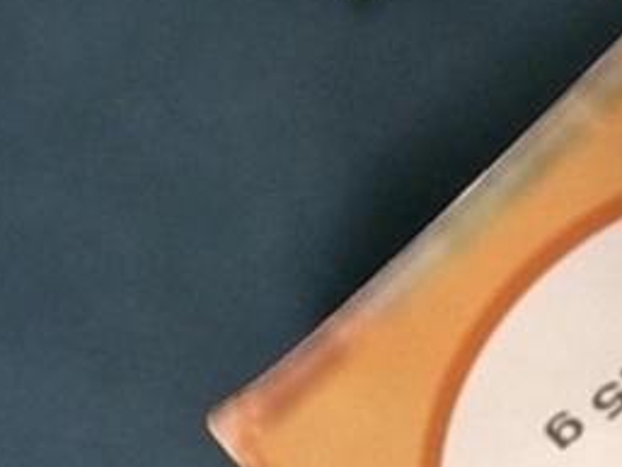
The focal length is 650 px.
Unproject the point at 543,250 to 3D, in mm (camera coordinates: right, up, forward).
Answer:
(25, -2, 67)

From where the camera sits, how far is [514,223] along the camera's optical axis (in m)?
0.068

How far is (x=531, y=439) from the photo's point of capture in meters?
0.069

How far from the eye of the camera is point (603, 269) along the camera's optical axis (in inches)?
2.57

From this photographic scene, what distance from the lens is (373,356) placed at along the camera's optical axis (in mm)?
75

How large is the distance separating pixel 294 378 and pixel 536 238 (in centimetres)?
3.3

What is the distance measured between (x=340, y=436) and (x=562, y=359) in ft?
0.093

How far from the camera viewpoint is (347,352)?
76 mm

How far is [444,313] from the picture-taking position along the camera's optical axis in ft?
0.234

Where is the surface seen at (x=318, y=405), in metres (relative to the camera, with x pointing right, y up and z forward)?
(0.000, -0.021, 0.078)

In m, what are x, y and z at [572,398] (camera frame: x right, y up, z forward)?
(0.028, -0.019, 0.067)

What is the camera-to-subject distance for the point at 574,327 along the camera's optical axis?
67 mm

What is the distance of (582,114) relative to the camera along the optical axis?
65mm

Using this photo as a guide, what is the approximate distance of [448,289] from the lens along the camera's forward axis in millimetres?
71
